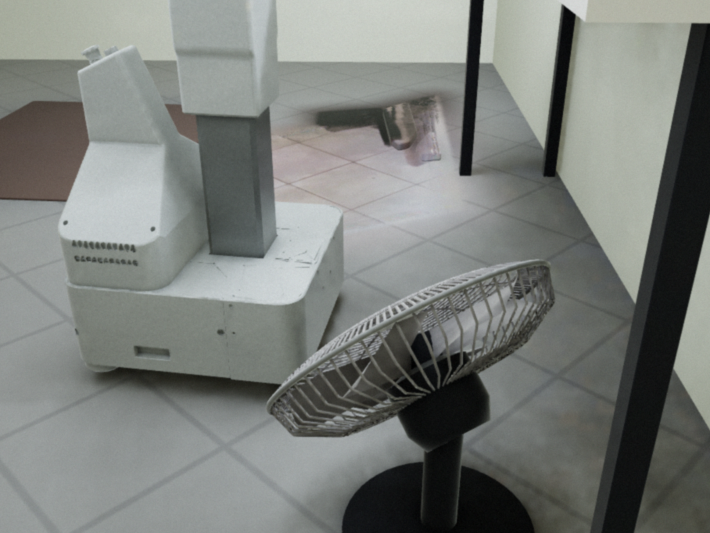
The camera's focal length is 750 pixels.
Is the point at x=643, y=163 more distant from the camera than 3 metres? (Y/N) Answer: N
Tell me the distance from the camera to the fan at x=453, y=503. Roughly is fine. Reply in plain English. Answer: From the viewpoint of this photo, the fan at x=453, y=503 is 1.2 metres away.
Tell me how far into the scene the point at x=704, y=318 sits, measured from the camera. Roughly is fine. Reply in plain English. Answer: In this image, the depth of the point at x=704, y=318 is roughly 1.5 metres.
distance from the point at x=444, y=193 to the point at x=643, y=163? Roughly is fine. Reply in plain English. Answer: Measured point to point, the point at x=444, y=193 and the point at x=643, y=163 are 0.8 metres apart.
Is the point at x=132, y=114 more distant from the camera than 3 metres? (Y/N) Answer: N
